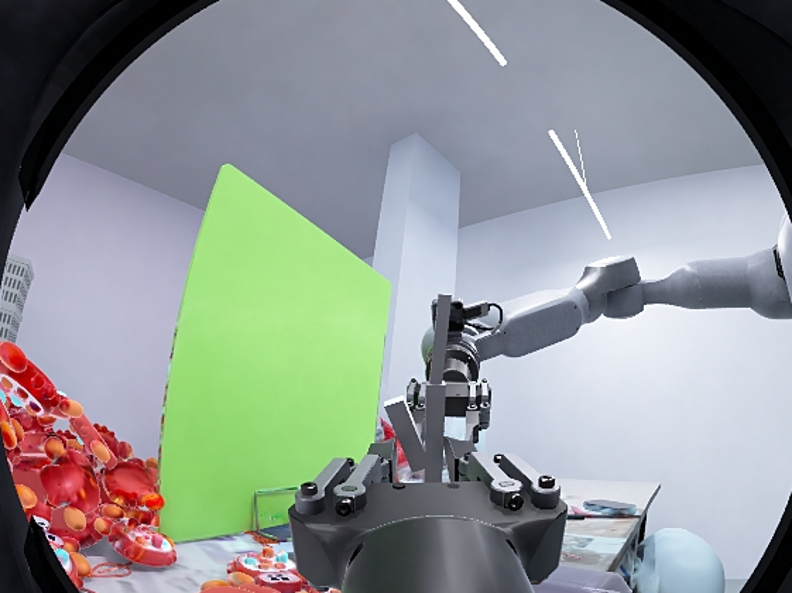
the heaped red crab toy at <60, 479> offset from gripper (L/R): 0.404 m left.
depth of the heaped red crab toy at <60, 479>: 0.290 m.
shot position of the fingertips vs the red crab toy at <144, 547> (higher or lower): Higher.
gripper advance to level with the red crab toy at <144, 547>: 0.086 m.
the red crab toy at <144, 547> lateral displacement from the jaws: 0.309 m left.
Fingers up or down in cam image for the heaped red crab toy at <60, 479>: Down.
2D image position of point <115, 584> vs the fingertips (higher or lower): Lower.
